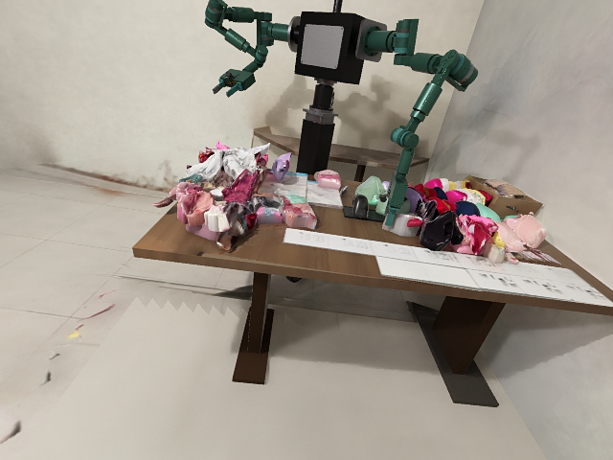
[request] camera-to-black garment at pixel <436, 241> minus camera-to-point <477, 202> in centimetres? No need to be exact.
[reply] -32
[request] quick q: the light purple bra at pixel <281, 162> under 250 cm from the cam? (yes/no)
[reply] yes
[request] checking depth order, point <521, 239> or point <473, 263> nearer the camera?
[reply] point <473, 263>
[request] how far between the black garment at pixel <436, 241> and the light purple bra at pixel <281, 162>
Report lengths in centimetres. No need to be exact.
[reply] 76
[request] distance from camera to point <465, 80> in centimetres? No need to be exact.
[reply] 103
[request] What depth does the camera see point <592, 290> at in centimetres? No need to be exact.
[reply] 101
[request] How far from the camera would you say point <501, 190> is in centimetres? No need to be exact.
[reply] 146
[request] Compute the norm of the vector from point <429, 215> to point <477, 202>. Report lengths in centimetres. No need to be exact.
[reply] 36
